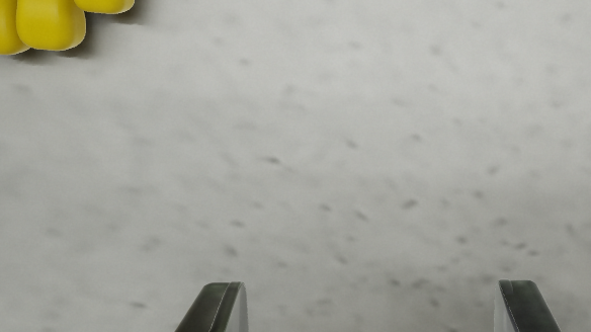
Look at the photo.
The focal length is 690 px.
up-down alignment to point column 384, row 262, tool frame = Down 15 mm
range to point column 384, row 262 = 171 mm
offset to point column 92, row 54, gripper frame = Left 64 mm, then up 36 mm, then forward 54 mm
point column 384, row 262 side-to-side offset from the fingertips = Right 2 mm
